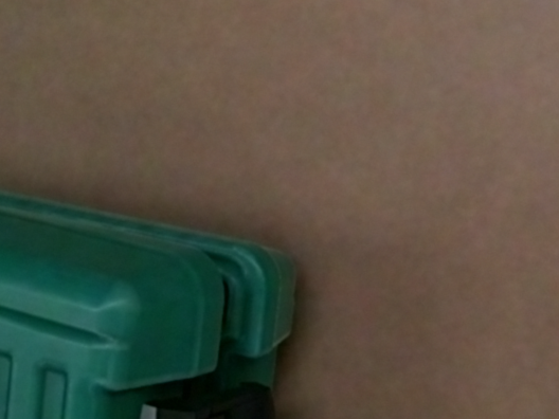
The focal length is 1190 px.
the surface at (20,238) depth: 0.316 meters
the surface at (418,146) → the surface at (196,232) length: 0.070 meters
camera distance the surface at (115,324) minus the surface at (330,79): -0.075 meters
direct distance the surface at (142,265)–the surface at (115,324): 0.019 meters
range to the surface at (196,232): 0.349 meters
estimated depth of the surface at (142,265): 0.301 meters
